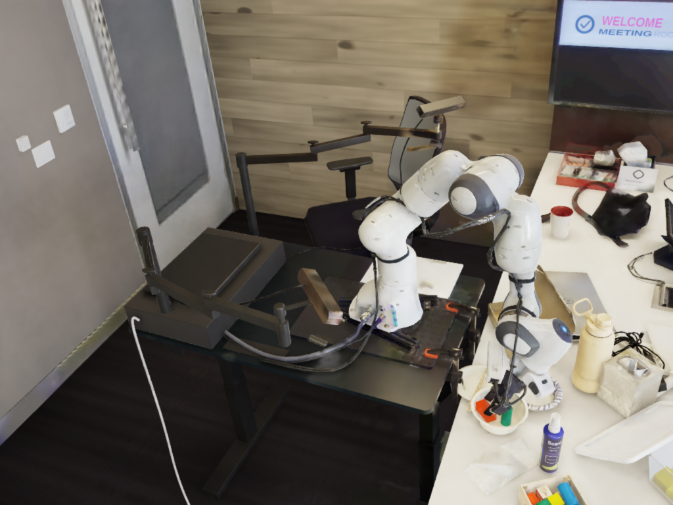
In this picture, how far from the camera is the water bottle at column 581, row 376?
A: 0.8 feet
B: 6.2 feet
C: 1.5 feet
D: 3.1 feet

B

distance camera the spot at pixel column 561, row 186
A: 9.5 feet
B: 4.9 feet

A

Work out how far the spot at pixel column 568, row 417 is from the camera's viewpoint.
A: 3.6 feet
B: 2.2 feet
C: 6.0 feet

C

Does the white lid at column 649, row 431 lie farther from the camera than the standing card at column 637, row 175?
A: No
B: Yes

A

